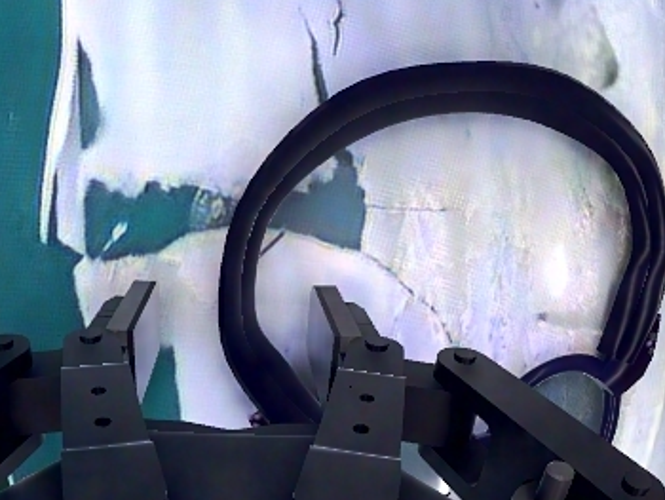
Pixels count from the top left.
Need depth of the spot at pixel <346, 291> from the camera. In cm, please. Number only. 17.1
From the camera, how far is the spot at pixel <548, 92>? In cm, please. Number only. 16.2
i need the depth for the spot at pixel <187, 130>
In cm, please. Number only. 15.4
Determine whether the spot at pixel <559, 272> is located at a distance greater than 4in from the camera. Yes.
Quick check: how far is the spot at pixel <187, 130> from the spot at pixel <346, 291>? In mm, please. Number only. 70
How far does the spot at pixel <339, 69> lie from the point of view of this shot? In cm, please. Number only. 16.0
